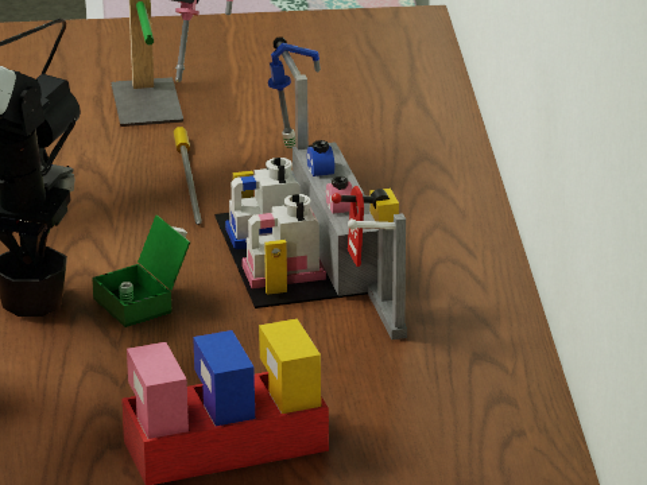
Operator: What's the difference between how far the spot at 411,33 is and how far the spot at 489,453 is from the camera?
Robot: 1.01 m.
Operator: Determine the distance from the blue box @ 221,392 to the crate @ 206,443.
Robot: 0.06 m.
Operator: Which is nearer to the camera, would you say: the crate @ 206,443 or the spot at 436,4?
Robot: The crate @ 206,443.
Operator: what is distance of the yellow box @ 285,346 to the camera
Robot: 2.98 m.
Operator: Between the grey stand @ 382,218 and the yellow box @ 285,346, what's the distance?
Robot: 0.31 m.
Operator: Tell me if the spot at 574,291 is nearer to the camera than 7 m. Yes or no?
Robot: Yes.
Operator: is the blue box @ 221,392 further away than 4 m from cam
Yes or no?
Robot: No.
